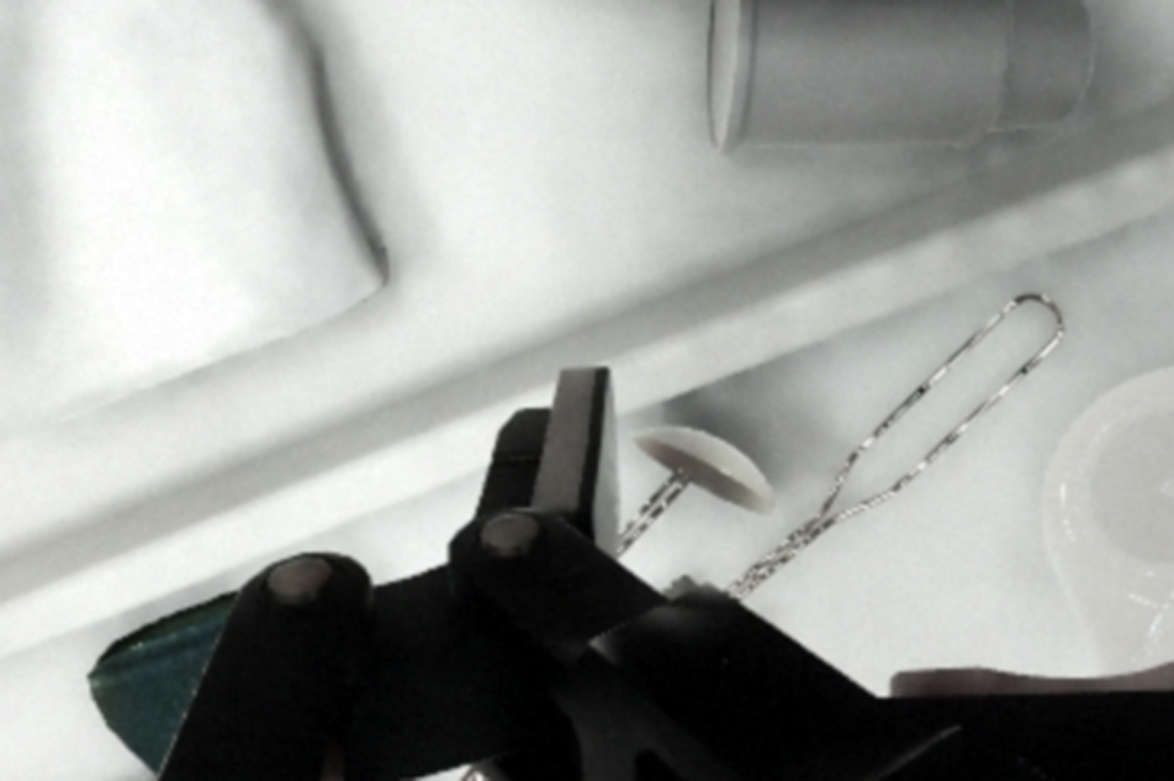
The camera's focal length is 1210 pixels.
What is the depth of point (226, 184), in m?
0.238
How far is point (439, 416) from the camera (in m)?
0.262
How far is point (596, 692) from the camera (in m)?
0.091
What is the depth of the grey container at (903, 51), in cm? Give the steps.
Real size ~ 7.4 cm
Edge pixels: (707, 59), (1093, 44)
Size in pixels = sqrt((1093 - 707)**2 + (59 - 44)**2) = 386 px
Distance = focal length * real size / size in pixels = 1210 * 7.4 / 386 = 23.2 cm
